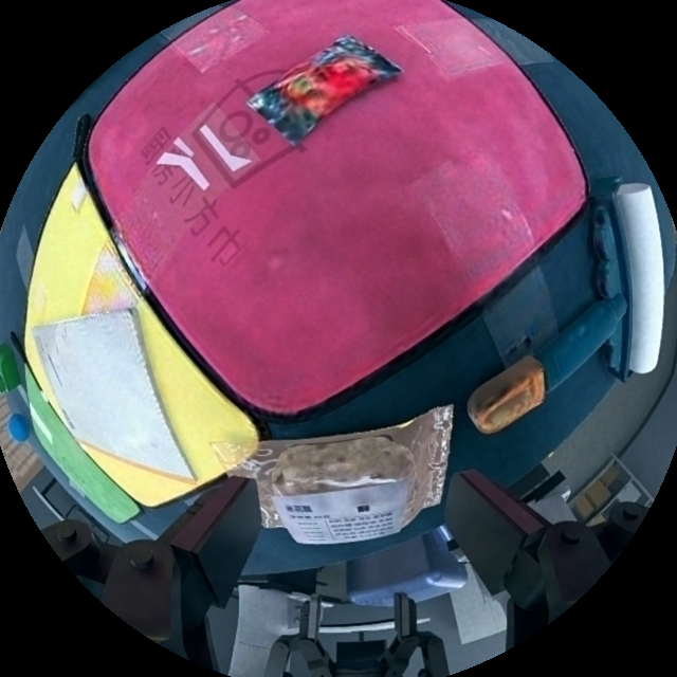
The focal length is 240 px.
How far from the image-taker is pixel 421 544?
0.316 metres

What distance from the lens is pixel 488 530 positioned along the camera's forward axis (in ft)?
0.126

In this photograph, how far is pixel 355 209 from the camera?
9.9 centimetres

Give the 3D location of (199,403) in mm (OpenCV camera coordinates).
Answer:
(-88, 41, 134)

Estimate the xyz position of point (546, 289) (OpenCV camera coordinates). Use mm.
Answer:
(130, -31, 112)

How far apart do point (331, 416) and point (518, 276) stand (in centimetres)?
13.5

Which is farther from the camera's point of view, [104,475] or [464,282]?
[104,475]

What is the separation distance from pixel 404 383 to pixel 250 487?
0.098 metres

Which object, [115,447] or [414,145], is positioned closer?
[414,145]

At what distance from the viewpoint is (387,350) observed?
12.2 cm

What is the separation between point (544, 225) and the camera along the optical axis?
9.6cm

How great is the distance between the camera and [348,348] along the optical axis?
121mm

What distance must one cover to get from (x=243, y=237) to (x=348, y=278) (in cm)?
5.4

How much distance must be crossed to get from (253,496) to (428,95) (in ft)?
0.618

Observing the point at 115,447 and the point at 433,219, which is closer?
the point at 433,219

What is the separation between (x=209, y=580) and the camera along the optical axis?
0.027 m

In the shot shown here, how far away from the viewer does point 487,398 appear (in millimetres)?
114
